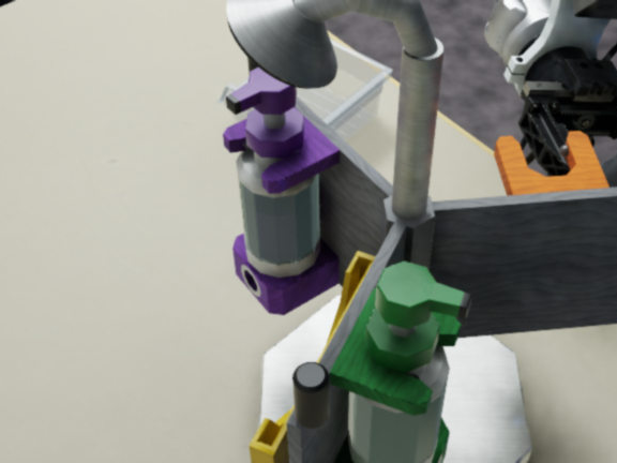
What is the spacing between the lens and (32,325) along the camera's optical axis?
0.607 meters

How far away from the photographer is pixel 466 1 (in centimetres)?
217.0

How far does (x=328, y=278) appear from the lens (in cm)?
51.3

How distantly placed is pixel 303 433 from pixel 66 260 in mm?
337

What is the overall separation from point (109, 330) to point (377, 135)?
10.11 inches

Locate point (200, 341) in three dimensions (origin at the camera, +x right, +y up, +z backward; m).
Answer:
(-0.069, -0.070, -0.596)

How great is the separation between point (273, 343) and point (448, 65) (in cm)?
152.0

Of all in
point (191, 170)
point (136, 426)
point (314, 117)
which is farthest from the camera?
point (191, 170)

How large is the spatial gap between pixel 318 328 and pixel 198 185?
0.168 meters

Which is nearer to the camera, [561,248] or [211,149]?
[561,248]

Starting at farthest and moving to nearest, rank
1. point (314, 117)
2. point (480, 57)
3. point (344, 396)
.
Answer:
point (480, 57) > point (314, 117) > point (344, 396)

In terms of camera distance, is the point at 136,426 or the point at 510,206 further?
the point at 136,426

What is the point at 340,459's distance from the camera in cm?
42.6

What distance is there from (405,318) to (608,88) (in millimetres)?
326

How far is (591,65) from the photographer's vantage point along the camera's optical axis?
0.607m

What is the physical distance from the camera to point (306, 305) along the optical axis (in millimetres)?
612

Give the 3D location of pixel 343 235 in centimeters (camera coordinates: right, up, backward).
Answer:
(1.8, -0.2, -48.8)

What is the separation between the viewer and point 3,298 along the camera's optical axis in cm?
62.2

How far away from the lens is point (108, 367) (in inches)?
23.01

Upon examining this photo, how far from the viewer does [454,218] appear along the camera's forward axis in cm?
42.4

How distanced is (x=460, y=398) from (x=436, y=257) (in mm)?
134

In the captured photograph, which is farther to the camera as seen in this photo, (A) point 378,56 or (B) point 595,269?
(A) point 378,56

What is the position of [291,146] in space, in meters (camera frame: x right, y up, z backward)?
(-0.008, 0.040, -0.438)
